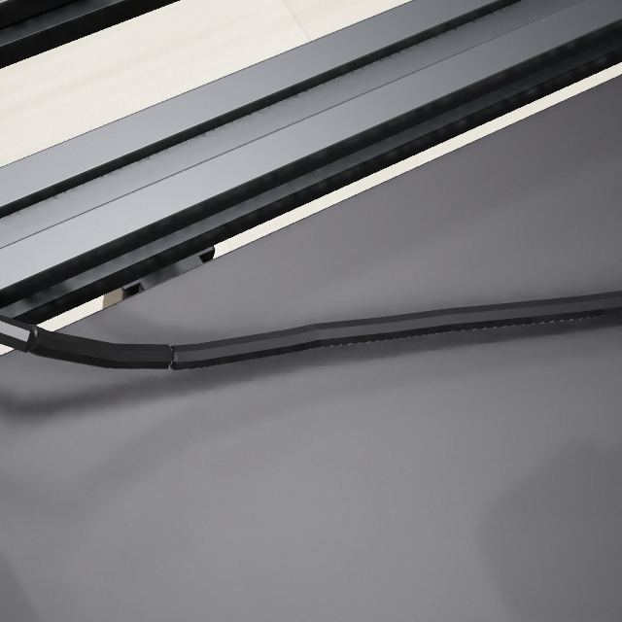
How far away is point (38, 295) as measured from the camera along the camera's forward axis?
14.55 inches

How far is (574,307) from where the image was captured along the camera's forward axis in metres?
0.389

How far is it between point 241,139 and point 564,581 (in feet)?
0.448

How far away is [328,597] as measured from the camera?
35.6 cm

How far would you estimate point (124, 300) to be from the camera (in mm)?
378

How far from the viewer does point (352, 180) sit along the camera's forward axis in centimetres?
40.8

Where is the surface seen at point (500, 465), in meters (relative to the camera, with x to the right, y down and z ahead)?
(0.048, 0.039, 0.377)

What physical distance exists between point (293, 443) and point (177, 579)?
45 mm

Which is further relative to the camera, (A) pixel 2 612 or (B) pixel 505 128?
(B) pixel 505 128

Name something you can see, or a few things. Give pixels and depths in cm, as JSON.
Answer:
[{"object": "black wire", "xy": [287, 343], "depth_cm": 36.8}]

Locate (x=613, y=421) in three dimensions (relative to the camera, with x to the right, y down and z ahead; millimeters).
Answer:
(78, 29, 388)

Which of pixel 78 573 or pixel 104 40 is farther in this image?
pixel 104 40

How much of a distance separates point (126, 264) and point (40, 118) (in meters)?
0.872

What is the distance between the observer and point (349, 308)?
0.388 meters

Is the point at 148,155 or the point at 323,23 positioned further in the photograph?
the point at 323,23

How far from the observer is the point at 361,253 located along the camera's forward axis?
0.395 meters

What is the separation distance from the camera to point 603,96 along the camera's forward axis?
16.91 inches

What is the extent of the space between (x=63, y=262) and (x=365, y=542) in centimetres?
9.9
